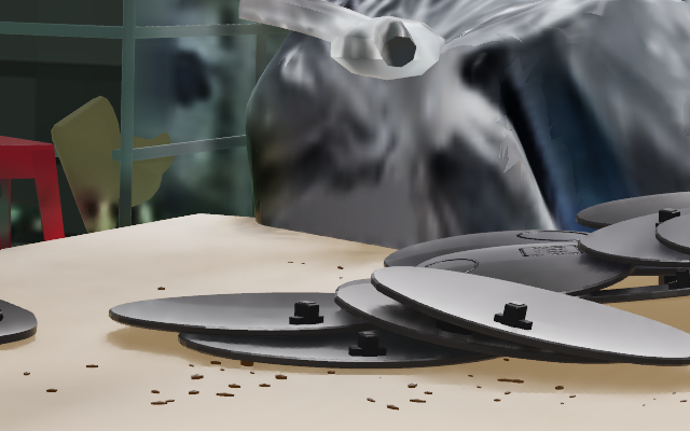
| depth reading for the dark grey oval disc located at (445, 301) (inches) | 20 |
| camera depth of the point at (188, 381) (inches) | 19 |
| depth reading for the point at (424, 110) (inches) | 28 |
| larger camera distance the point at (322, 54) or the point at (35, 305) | point at (322, 54) |
